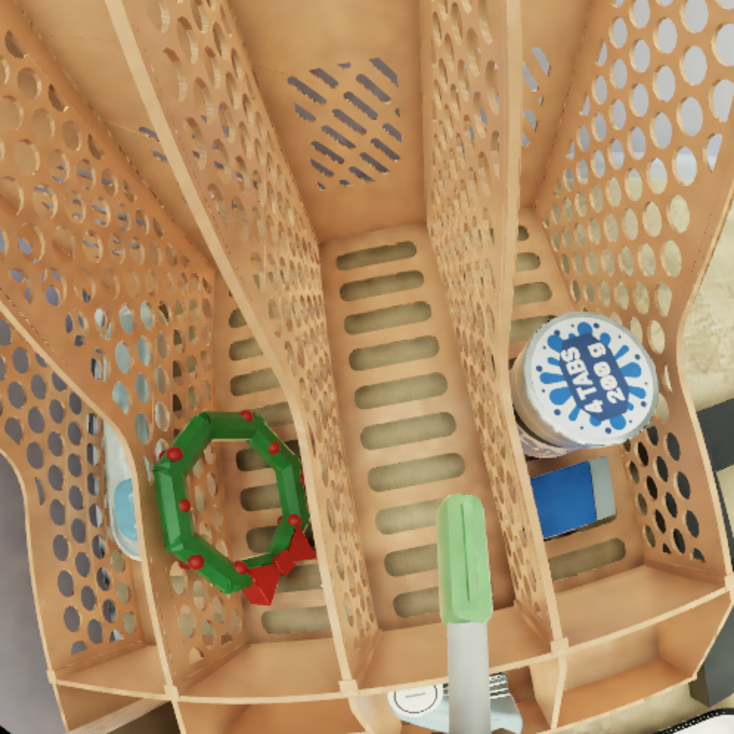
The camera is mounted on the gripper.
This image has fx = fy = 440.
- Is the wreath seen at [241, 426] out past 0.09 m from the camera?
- yes
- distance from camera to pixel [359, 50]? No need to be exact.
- 0.17 m
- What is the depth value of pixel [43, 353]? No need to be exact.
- 0.13 m
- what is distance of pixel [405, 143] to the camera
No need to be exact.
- 0.23 m
